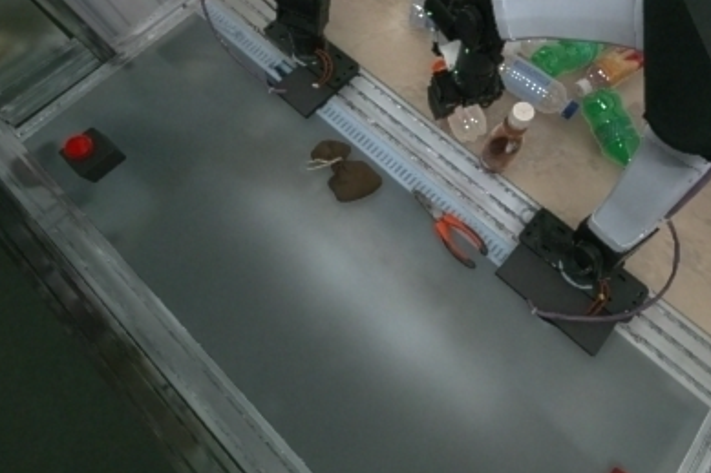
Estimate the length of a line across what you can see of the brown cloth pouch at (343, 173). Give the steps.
Actual size ≈ 13.0 cm
Opposite edges: (316, 146), (367, 197)
Size in the image = sqrt((367 - 316)^2 + (197 - 146)^2) = 72 px
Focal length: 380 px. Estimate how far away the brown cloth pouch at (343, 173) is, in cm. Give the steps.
Distance = focal length * actual size / size in the image = 380 * 13.0 / 72 = 68.6 cm
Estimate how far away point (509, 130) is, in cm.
55.1
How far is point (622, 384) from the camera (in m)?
0.562
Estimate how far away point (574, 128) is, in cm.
70.2
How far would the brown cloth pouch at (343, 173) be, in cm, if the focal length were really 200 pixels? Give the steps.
Distance = focal length * actual size / size in the image = 200 * 13.0 / 72 = 36.1 cm
